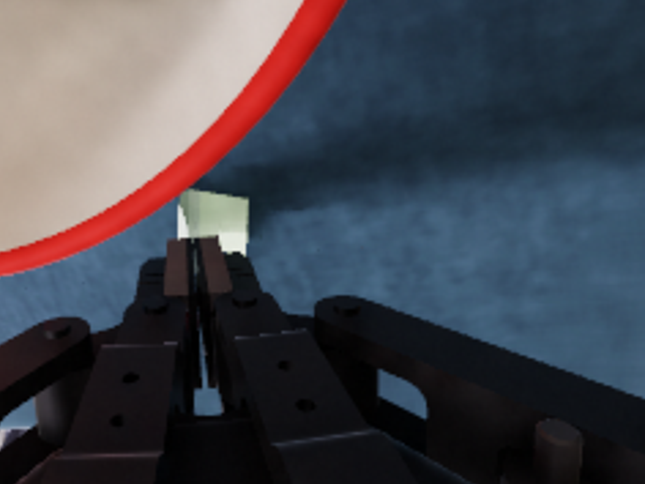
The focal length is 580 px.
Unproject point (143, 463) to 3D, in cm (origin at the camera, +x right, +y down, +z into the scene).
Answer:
(-2.0, 2.3, 6.3)

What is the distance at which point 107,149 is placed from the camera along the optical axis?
0.061 meters

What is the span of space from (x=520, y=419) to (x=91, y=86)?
3.04 inches

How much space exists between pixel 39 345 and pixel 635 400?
0.089 m

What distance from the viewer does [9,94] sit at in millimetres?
83

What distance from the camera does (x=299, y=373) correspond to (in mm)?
85

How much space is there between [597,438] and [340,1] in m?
0.069

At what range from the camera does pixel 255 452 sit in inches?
3.11

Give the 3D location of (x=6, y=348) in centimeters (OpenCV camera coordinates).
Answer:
(-5.6, 1.9, 9.5)

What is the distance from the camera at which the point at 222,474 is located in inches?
2.95

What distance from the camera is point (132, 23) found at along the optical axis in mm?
103

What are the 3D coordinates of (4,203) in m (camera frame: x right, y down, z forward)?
(-0.037, -0.004, 0.060)

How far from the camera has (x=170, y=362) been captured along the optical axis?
0.085 m

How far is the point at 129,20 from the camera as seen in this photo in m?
0.105

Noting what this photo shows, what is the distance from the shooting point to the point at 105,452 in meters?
0.067
